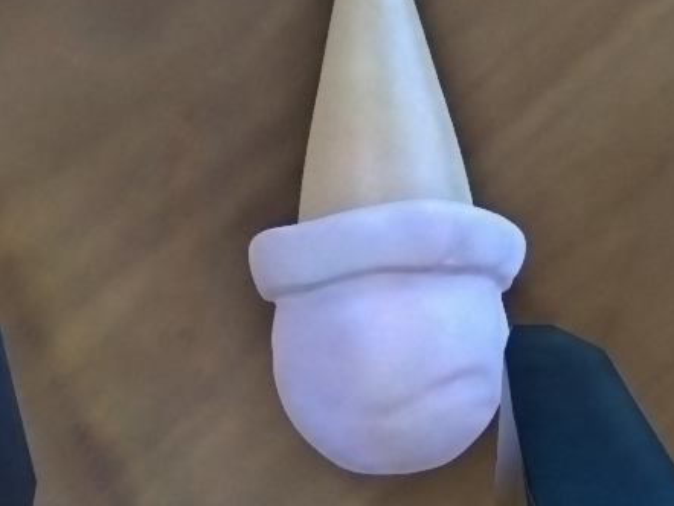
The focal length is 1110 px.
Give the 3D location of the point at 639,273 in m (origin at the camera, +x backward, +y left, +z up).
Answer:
(-0.190, -0.052, -0.004)

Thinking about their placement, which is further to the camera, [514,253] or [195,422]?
[195,422]

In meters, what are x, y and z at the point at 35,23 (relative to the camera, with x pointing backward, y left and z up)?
(-0.190, 0.051, 0.039)

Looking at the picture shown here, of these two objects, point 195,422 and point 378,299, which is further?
point 195,422

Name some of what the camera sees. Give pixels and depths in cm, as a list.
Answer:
- ice cream cone toy (366, 311): 15.2 cm

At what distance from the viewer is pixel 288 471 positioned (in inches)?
7.62

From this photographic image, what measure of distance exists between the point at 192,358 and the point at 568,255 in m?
0.067

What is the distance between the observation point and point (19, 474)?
0.406ft

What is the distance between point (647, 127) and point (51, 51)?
0.103m

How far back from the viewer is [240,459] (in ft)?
0.636

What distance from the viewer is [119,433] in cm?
19.4

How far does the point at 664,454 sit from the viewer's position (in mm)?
99

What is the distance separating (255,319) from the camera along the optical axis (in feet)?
0.631

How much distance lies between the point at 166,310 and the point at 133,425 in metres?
0.021

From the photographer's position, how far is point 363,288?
0.504 feet

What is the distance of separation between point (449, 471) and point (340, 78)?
0.071 m

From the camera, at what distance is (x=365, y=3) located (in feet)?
0.570
